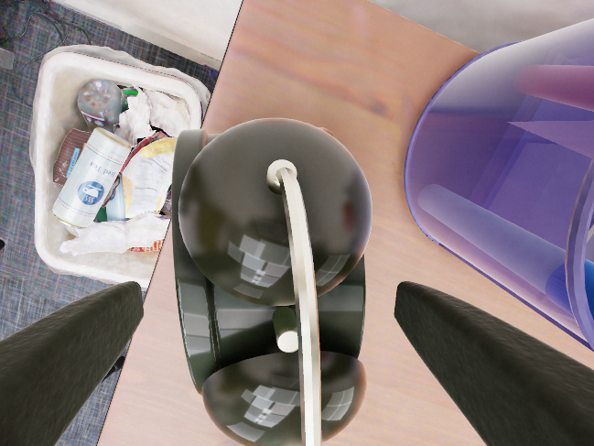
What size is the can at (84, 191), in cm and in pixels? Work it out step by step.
Physical size ≈ 15.1 cm
Endpoints: (67, 225), (115, 134)
Size in the image = √((115 − 67)² + (225 − 134)²) = 103 px
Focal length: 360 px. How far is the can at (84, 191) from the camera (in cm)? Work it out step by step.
Distance = focal length × physical size ÷ size in the image = 360 × 15.1 ÷ 103 = 52.8 cm
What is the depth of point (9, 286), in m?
1.014
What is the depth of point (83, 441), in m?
1.180
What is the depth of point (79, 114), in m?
0.579
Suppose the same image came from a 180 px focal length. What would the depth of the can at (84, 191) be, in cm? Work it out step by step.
Distance = focal length × physical size ÷ size in the image = 180 × 15.1 ÷ 103 = 26.4 cm
